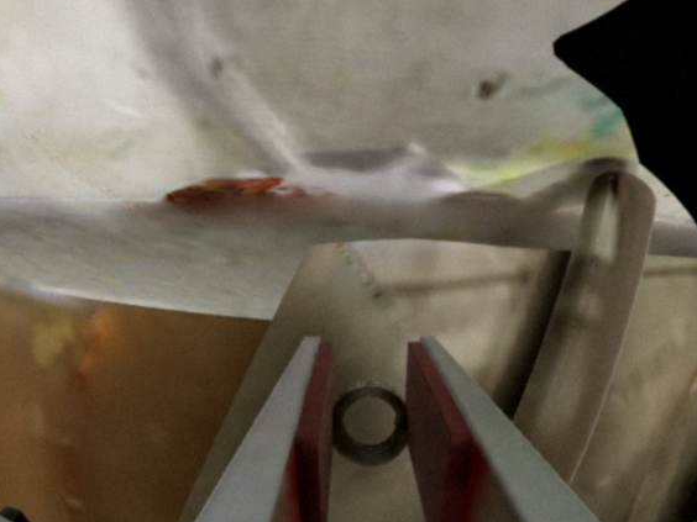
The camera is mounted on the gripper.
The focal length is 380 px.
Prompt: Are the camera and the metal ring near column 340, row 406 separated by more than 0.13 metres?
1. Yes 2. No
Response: 2

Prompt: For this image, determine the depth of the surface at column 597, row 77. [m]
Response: 0.013 metres.

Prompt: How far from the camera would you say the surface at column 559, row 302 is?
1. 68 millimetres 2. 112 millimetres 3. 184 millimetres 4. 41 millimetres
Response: 2

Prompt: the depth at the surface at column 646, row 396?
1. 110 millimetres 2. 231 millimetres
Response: 1

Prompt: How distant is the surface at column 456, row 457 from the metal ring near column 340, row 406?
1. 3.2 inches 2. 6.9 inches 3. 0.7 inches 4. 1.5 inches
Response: 4

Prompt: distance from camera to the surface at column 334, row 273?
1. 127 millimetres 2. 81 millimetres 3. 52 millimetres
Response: 1

